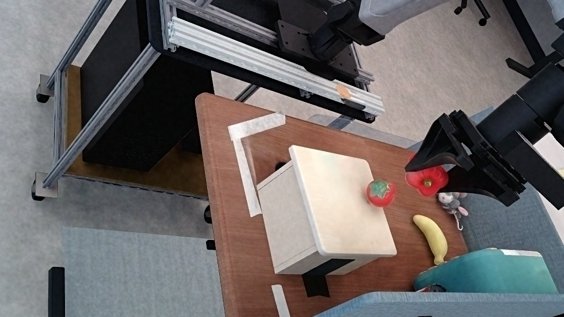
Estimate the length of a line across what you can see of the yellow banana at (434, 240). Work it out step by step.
Physical size ≈ 8.2 cm
Edge pixels: (422, 215), (443, 257)
Size in the image = √((443 - 422)² + (257 - 215)²) = 47 px
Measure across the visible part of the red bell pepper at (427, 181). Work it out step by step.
Physical size ≈ 4.8 cm
Edge pixels: (409, 185), (448, 178)
Size in the image = √((448 - 409)² + (185 - 178)²) = 40 px
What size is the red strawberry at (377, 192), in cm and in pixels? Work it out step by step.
Physical size ≈ 4.0 cm
Edge pixels: (365, 192), (395, 192)
Size in the image = 395 - 365 = 30 px
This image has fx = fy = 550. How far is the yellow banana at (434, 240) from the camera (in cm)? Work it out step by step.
Depth = focal length · physical size / size in the image = 550 · 8.2 / 47 = 96.0 cm
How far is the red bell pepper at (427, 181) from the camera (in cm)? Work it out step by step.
Depth = focal length · physical size / size in the image = 550 · 4.8 / 40 = 66.0 cm
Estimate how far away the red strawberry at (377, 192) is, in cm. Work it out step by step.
Depth = focal length · physical size / size in the image = 550 · 4.0 / 30 = 73.3 cm
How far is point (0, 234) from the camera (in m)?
1.182
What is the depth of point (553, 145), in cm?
155.0
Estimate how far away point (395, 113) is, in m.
2.607
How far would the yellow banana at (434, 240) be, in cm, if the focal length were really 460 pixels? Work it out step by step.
Depth = focal length · physical size / size in the image = 460 · 8.2 / 47 = 80.3 cm
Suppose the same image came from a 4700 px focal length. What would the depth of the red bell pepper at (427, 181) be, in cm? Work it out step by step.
Depth = focal length · physical size / size in the image = 4700 · 4.8 / 40 = 564.0 cm
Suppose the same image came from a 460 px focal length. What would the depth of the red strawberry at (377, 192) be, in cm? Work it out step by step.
Depth = focal length · physical size / size in the image = 460 · 4.0 / 30 = 61.3 cm
